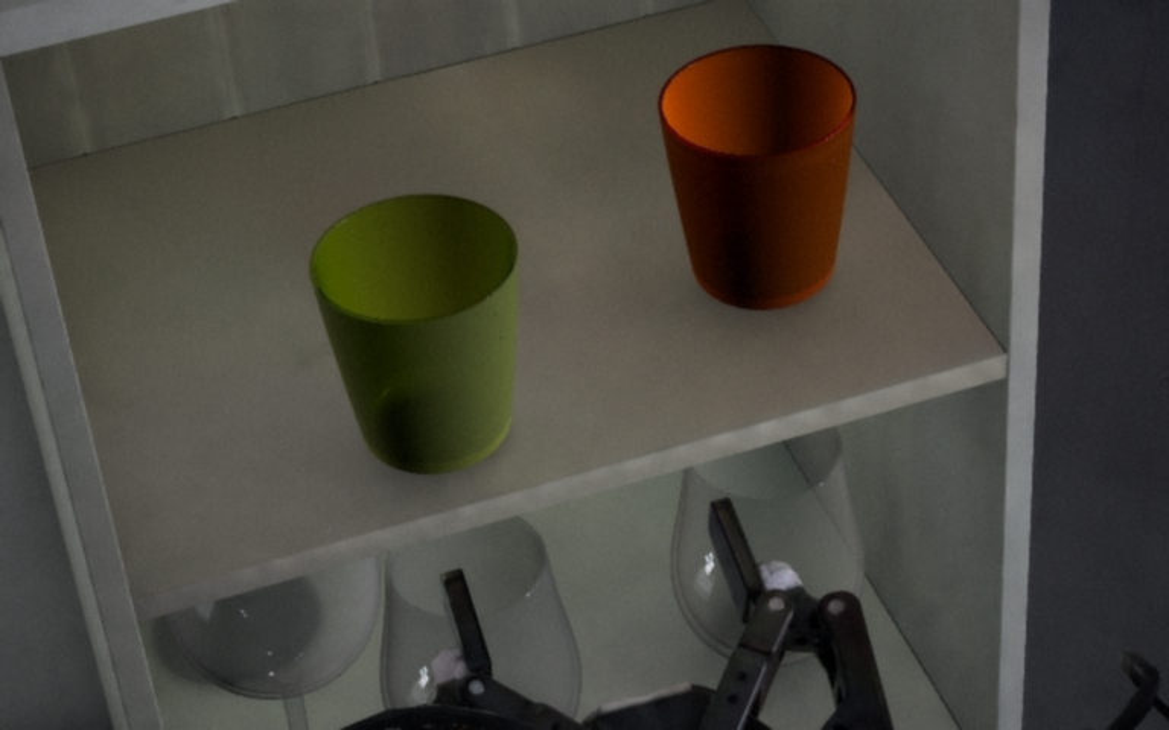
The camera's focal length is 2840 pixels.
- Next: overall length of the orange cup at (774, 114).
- 105 millimeters
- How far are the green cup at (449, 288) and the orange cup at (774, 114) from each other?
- 156 millimeters
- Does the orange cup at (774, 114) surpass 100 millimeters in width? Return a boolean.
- false
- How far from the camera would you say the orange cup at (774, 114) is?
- 1137 millimeters
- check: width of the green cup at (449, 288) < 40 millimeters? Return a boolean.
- false
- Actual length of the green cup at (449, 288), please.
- 104 millimeters
